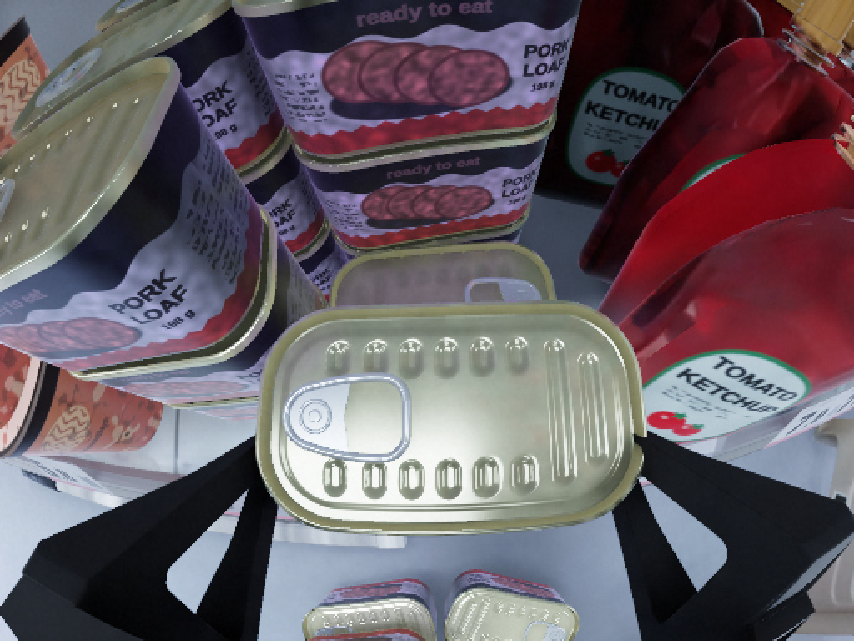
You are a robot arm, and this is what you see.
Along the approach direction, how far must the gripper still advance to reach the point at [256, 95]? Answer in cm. 3.9 cm from the fingertips.
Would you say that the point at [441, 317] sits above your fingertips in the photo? Yes.
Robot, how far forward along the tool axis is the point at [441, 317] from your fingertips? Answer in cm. Approx. 1.0 cm.
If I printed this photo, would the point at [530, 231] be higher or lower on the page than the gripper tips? In the photo, the point at [530, 231] appears higher than the gripper tips.
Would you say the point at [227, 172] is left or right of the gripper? Easy: left.
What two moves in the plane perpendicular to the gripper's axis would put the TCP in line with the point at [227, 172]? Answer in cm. Move 5.4 cm left and 7.6 cm up.
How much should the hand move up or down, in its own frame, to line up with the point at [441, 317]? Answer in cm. It's 3.6 cm up.
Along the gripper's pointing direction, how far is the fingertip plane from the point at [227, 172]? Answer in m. The point at [227, 172]: 0.010 m.
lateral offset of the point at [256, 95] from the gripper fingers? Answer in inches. 2.3 in left, roughly.
